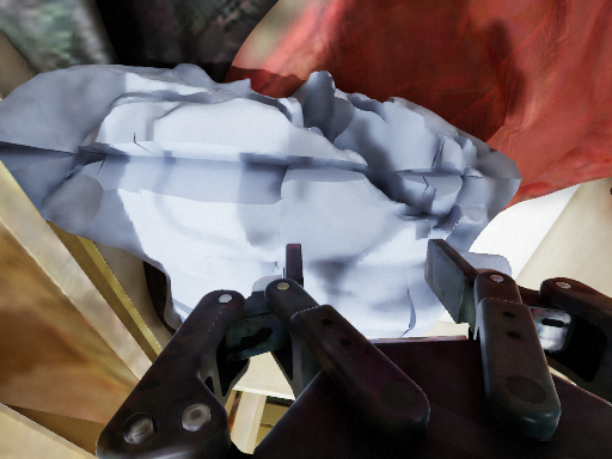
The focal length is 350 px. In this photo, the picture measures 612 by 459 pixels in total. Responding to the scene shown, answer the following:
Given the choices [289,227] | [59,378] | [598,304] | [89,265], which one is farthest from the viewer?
[89,265]

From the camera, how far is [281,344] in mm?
118

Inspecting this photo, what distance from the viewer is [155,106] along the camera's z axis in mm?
162

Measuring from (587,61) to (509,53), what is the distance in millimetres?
58

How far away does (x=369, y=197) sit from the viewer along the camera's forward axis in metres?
0.177

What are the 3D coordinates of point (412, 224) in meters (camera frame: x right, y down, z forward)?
(0.058, -0.003, 0.190)

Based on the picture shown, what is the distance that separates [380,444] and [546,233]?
0.387m

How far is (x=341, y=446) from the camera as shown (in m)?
0.065

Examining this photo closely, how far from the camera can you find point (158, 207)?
0.173m

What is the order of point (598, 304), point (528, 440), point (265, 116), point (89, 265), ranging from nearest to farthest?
point (528, 440)
point (598, 304)
point (265, 116)
point (89, 265)

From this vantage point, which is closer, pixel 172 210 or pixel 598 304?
pixel 598 304

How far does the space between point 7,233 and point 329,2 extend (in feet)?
0.665

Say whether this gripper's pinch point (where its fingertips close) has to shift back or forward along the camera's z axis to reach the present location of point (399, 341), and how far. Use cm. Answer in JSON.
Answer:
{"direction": "back", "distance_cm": 7.4}

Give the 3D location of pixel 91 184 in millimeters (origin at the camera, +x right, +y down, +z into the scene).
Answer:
(-108, -23, 177)

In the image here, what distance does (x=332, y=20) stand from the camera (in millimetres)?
192

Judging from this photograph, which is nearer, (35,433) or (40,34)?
(35,433)

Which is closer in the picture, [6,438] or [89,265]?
[6,438]

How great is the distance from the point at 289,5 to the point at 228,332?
0.586ft

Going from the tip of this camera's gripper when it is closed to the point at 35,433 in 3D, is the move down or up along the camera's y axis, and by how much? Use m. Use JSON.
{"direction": "down", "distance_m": 0.058}

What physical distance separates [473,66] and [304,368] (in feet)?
0.634

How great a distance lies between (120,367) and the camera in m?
0.290

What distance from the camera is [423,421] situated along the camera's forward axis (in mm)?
63

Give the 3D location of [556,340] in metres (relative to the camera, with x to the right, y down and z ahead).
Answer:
(0.081, 0.036, 0.114)

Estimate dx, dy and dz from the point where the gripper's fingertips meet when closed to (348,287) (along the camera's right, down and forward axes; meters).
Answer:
(-0.003, 0.019, 0.024)

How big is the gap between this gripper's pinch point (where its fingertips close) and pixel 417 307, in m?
0.041

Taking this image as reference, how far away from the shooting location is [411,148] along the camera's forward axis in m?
0.172

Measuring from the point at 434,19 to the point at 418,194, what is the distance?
9.5cm
